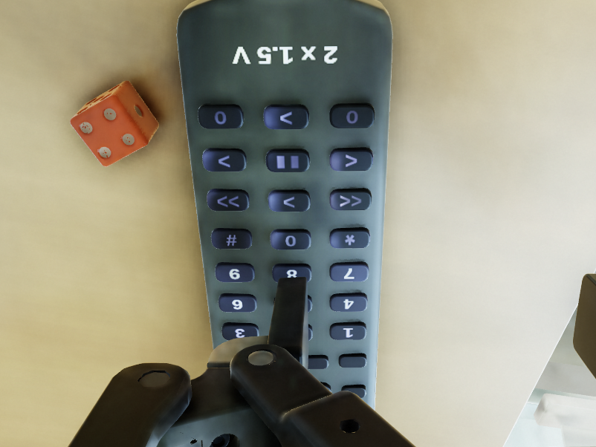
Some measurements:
The distance of the orange die at (114, 136) from pixel (75, 99) is about 20 millimeters.
The nearer to the camera, of pixel (170, 387) and the orange die at (114, 136), is pixel (170, 387).
Pixel (338, 90) sits 146 millimeters from the camera.
